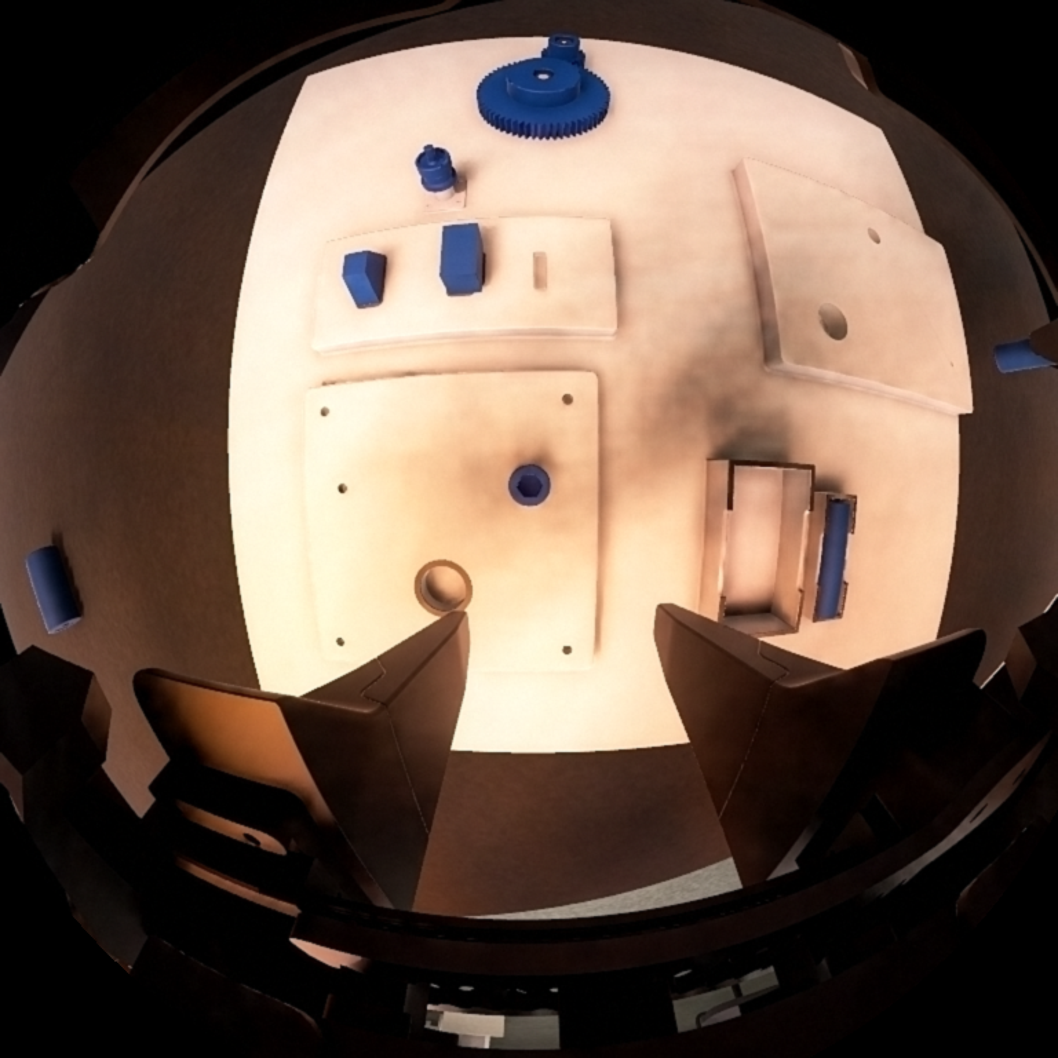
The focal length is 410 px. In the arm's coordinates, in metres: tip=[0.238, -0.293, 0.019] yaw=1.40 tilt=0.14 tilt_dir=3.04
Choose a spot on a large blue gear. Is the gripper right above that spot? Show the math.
Large blue gear: pixel (580, 99)
Where the gripper would land: (556, 586)
Error right in the image ≈ 0.020 m
Error up in the image ≈ 0.217 m
Image right, in the arm's axes = (cos(yaw), sin(yaw)) = (cos(1.40), sin(1.40)) = (0.170, 0.985)
Image up, in the arm's axes = (-sin(yaw), cos(yaw)) = (-0.985, 0.170)
Move = error right * image right + error up * image up = 0.020 * (0.170, 0.985) + 0.217 * (-0.985, 0.170) = (-0.210, 0.057) m
New position = tip + move = (0.238, -0.293) + (-0.210, 0.057) = (0.028, -0.236) m
Length of the move = sqrt((-0.210)^2 + 0.057^2) = 0.218 m
Lined up (within 0.02 m)? 0.218 >= 0.02, so no
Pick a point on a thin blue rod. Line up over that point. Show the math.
Thin blue rod: pixel (830, 582)
Where the gripper would land: (556, 586)
Error right in the image ≈ 0.115 m
Error up in the image ≈ -0.004 m
Image right, in the arm's axes = (cos(yaw), sin(yaw)) = (cos(1.40), sin(1.40)) = (0.170, 0.985)
Image up, in the arm's axes = (-sin(yaw), cos(yaw)) = (-0.985, 0.170)
Move = error right * image right + error up * image up = 0.115 * (0.170, 0.985) + (-0.004) * (-0.985, 0.170) = (0.023, 0.113) m
New position = tip + move = (0.238, -0.293) + (0.023, 0.113) = (0.261, -0.180) m
Length of the move = sqrt(0.023^2 + 0.113^2) = 0.115 m
Lined up before moving (within 0.02 m)? 0.115 >= 0.02, so no
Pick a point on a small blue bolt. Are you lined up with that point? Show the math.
Small blue bolt: pixel (524, 488)
Where the gripper would land: (556, 586)
Error right in the image ≈ -0.010 m
Error up in the image ≈ 0.036 m
Image right, in the arm's axes = (cos(yaw), sin(yaw)) = (cos(1.40), sin(1.40)) = (0.170, 0.985)
Image up, in the arm's axes = (-sin(yaw), cos(yaw)) = (-0.985, 0.170)
Move = error right * image right + error up * image up = -0.010 * (0.170, 0.985) + 0.036 * (-0.985, 0.170) = (-0.037, -0.004) m
New position = tip + move = (0.238, -0.293) + (-0.037, -0.004) = (0.201, -0.297) m
Length of the move = sqrt((-0.037)^2 + (-0.004)^2) = 0.037 m
Lined up (within 0.02 m)? 0.037 >= 0.02, so no
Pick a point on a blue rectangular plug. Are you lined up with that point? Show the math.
Blue rectangular plug: pixel (469, 270)
Where the gripper would land: (556, 586)
Error right in the image ≈ -0.026 m
Error up in the image ≈ 0.108 m
Image right, in the arm's axes = (cos(yaw), sin(yaw)) = (cos(1.40), sin(1.40)) = (0.170, 0.985)
Image up, in the arm's axes = (-sin(yaw), cos(yaw)) = (-0.985, 0.170)
Move = error right * image right + error up * image up = -0.026 * (0.170, 0.985) + 0.108 * (-0.985, 0.170) = (-0.111, -0.007) m
New position = tip + move = (0.238, -0.293) + (-0.111, -0.007) = (0.127, -0.300) m
Length of the move = sqrt((-0.111)^2 + (-0.007)^2) = 0.111 m
Lined up (within 0.02 m)? 0.111 >= 0.02, so no
